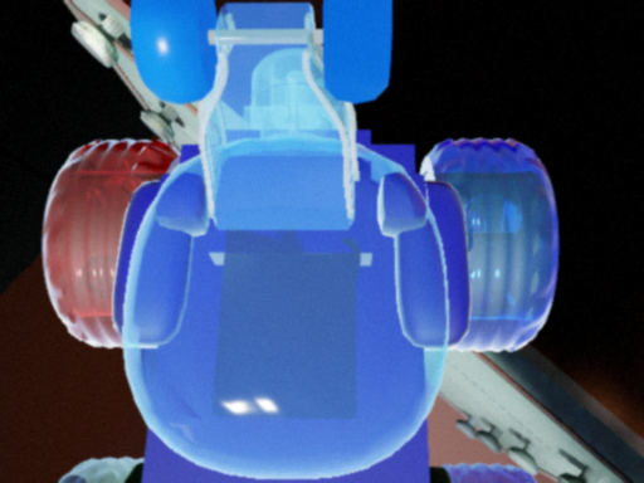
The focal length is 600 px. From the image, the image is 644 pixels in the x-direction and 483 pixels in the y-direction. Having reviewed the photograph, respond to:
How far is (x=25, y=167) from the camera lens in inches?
35.74

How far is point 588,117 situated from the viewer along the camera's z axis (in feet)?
1.012

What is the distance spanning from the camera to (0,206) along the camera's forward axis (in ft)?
2.944

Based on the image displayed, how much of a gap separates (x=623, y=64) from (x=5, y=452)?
112.8cm

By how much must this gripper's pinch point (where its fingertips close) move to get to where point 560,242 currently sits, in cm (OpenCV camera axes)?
(12.5, -6.6, 13.6)

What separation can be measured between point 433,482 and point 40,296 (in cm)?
110.8

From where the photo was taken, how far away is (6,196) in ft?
2.929

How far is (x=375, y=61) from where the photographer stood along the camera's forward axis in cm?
9.3

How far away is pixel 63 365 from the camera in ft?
3.557

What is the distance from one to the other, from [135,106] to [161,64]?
3.210 ft

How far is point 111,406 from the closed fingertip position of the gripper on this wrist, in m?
1.006

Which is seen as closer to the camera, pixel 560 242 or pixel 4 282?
pixel 560 242

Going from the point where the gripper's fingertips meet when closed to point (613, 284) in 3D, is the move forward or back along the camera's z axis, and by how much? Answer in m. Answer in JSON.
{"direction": "forward", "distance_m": 0.132}

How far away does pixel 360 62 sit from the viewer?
92 millimetres

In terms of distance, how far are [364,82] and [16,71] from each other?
0.766 meters

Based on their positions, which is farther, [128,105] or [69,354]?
[69,354]

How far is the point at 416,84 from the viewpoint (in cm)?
31.3

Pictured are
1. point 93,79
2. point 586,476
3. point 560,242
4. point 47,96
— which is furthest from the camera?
point 93,79

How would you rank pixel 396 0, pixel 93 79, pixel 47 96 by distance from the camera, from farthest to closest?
pixel 93 79, pixel 47 96, pixel 396 0

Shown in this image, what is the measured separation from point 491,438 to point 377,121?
0.588m

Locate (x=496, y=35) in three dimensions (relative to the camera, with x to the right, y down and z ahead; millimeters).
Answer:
(92, -108, 317)

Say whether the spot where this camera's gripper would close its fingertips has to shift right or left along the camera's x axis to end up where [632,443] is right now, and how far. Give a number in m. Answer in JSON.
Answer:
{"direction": "right", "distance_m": 0.163}

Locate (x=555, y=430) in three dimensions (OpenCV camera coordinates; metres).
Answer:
(0.187, 0.151, 0.483)

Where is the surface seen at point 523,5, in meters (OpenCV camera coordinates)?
(0.107, -0.125, 0.320)

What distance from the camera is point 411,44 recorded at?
317 mm

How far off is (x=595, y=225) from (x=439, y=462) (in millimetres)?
849
